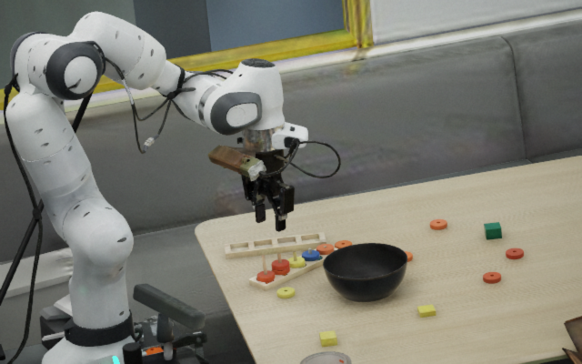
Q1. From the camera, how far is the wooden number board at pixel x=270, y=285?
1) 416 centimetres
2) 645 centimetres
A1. 1

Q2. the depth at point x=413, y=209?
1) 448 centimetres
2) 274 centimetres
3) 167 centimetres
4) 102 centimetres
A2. 1

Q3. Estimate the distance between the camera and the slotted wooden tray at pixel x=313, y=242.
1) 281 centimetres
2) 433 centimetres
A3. 2

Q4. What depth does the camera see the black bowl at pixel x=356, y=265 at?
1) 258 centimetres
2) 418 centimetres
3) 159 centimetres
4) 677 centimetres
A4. 2

